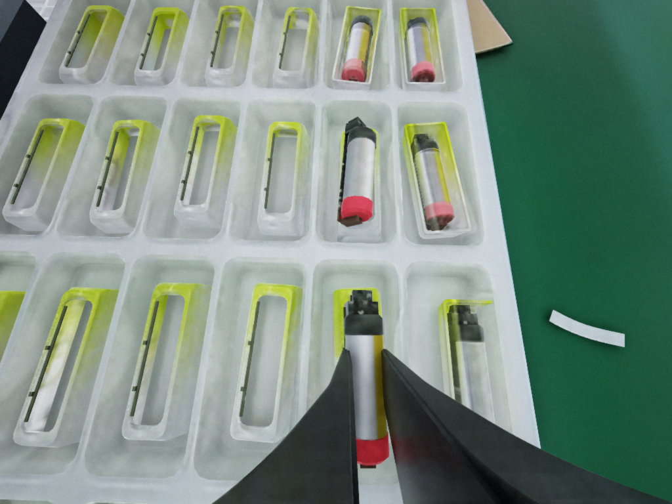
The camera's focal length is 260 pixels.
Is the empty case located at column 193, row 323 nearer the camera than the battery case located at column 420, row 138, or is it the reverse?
the empty case
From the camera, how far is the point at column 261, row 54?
7.7 in
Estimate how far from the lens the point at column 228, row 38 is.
8.5 in
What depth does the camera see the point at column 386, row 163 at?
6.7 in
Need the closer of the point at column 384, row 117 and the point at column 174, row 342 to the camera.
the point at column 174, row 342
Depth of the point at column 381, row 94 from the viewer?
6.9 in
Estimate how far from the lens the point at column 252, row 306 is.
5.4 in
